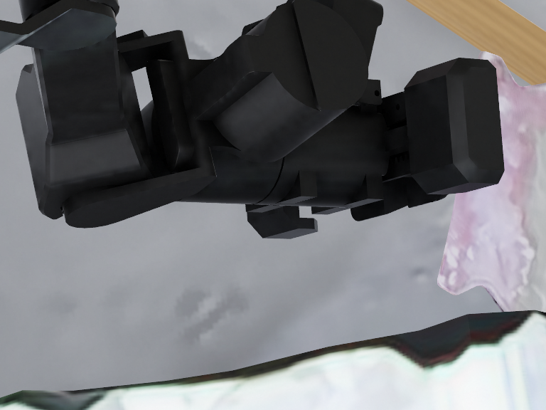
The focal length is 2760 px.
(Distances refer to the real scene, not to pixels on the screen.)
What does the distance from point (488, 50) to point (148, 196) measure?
366 millimetres

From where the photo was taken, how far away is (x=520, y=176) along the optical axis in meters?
1.465

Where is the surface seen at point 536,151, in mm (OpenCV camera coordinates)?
(141, -28, 1474)

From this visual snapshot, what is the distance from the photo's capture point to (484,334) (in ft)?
3.894

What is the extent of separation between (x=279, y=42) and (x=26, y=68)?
4.66 inches

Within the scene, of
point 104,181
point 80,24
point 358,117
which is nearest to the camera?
point 80,24

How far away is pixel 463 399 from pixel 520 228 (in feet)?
0.940

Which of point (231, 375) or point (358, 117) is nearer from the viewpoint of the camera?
point (231, 375)

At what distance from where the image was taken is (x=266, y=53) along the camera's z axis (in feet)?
4.144

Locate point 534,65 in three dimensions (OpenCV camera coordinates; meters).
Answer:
(0.151, -0.080, 1.586)

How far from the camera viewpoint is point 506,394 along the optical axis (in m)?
1.180

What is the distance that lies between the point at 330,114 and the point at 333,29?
43 mm

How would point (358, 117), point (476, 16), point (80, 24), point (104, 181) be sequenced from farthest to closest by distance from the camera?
point (476, 16) → point (358, 117) → point (104, 181) → point (80, 24)

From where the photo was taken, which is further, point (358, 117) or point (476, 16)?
point (476, 16)

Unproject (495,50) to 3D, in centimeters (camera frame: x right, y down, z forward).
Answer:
(12.8, -8.9, 159.5)

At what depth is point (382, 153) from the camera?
4.530 feet

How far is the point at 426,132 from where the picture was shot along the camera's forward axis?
1.346 metres

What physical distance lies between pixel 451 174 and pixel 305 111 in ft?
0.334

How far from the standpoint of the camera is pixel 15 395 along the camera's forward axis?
1.196 m

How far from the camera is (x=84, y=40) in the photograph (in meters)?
1.141

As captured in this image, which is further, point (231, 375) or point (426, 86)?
point (426, 86)

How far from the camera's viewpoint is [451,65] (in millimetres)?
1339

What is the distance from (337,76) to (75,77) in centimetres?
14.6
